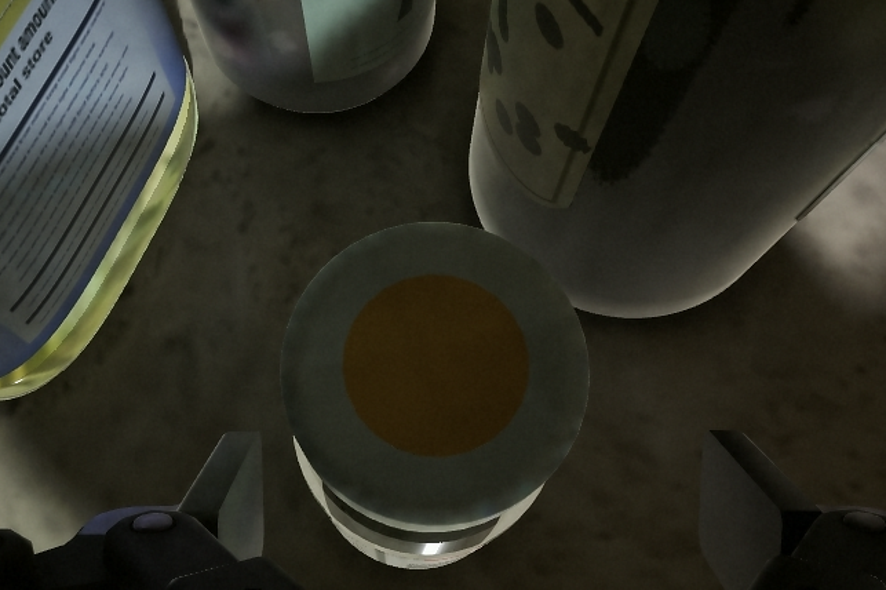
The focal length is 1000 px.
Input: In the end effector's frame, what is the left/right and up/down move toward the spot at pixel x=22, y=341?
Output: The sideways and vertical offset from the gripper's axis to the spot at pixel x=22, y=341 is 0.096 meters left and 0.015 meters up.
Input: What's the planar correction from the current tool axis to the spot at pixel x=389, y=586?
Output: It's 0.018 meters left and 0.048 meters down in the gripper's frame.
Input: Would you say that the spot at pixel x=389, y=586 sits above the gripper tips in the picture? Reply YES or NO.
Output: NO.
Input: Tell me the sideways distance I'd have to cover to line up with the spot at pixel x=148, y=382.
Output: Just about 0.079 meters left.
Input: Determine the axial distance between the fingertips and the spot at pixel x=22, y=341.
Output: 0.041 meters from the fingertips.
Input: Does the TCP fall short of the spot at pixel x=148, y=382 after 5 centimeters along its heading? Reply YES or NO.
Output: YES.
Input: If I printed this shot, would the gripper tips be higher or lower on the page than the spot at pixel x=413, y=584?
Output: In the shot, the gripper tips appear higher than the spot at pixel x=413, y=584.
